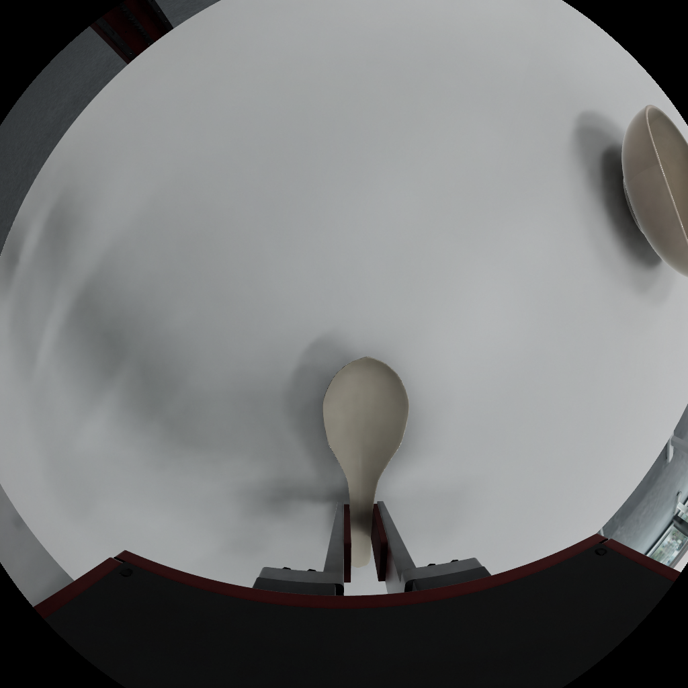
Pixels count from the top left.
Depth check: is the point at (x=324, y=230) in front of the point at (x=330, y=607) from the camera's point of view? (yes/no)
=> no
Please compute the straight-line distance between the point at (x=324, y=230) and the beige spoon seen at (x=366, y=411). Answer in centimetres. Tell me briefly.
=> Roughly 9.4 centimetres.
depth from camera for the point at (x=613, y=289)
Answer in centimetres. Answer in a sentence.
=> Its depth is about 14.2 centimetres.
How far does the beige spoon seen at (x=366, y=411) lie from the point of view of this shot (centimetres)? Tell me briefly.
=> 12.4 centimetres.
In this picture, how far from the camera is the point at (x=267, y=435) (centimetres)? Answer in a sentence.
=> I'd say 15.4 centimetres.
